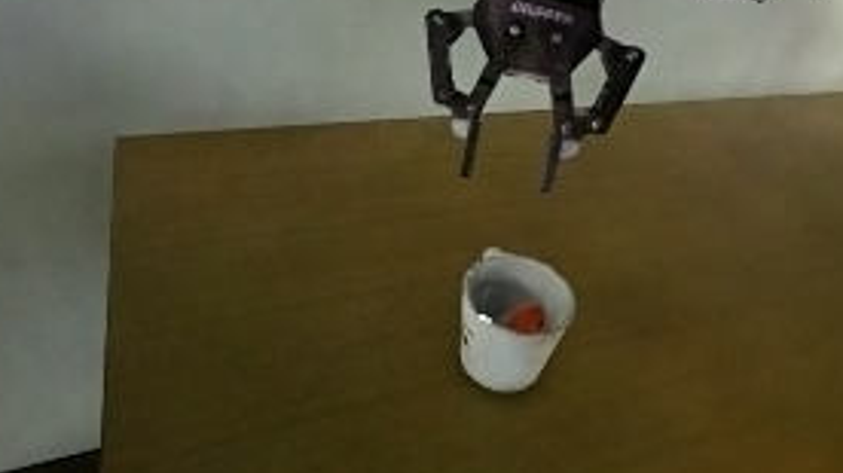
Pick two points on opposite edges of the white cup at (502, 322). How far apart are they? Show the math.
True size ≈ 11.8 cm
Edge pixels: (470, 377), (539, 262)
Size in the image = √((539 − 470)² + (377 − 262)²) = 134 px
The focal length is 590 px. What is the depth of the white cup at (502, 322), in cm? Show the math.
Depth = focal length × true size ÷ size in the image = 590 × 11.8 ÷ 134 = 52.0 cm
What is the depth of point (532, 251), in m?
0.688
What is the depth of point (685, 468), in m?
0.489
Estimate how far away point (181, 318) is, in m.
0.530
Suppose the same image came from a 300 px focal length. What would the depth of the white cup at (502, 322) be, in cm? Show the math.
Depth = focal length × true size ÷ size in the image = 300 × 11.8 ÷ 134 = 26.4 cm
